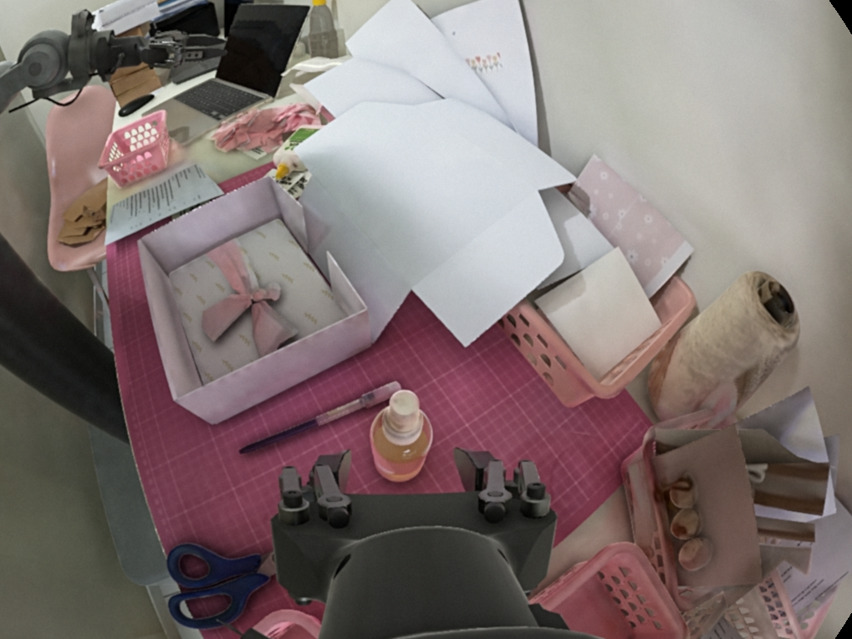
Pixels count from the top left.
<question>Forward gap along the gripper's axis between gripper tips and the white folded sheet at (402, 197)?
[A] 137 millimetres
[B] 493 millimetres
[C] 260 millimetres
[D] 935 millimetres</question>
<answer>A</answer>
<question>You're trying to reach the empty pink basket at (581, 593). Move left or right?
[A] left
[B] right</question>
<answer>B</answer>
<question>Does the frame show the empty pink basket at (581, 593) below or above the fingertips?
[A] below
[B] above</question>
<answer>A</answer>
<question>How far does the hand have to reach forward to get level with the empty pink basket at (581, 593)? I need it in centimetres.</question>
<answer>1.1 centimetres</answer>
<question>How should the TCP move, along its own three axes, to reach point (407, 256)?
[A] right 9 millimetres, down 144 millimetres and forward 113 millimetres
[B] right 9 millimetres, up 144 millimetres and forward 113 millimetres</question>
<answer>B</answer>
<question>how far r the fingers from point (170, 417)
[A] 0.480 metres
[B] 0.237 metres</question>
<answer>B</answer>
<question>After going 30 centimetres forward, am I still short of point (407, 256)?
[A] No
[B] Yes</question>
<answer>A</answer>
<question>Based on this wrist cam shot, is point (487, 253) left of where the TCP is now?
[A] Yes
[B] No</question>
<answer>B</answer>
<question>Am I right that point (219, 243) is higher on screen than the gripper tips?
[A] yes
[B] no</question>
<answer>A</answer>
